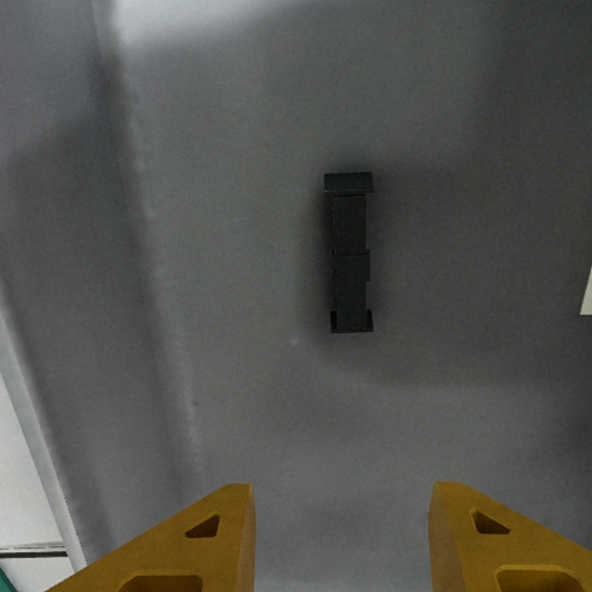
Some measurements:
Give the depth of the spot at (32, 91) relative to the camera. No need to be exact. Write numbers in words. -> five inches
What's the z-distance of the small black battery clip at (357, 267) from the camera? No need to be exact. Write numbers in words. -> six inches
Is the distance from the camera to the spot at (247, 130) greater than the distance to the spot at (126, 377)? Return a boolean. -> false
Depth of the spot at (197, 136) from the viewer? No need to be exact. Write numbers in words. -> six inches
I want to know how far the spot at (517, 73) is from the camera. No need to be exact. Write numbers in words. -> five inches
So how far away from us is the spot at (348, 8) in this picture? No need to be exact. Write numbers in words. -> five inches
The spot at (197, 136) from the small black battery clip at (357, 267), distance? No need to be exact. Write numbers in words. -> two inches
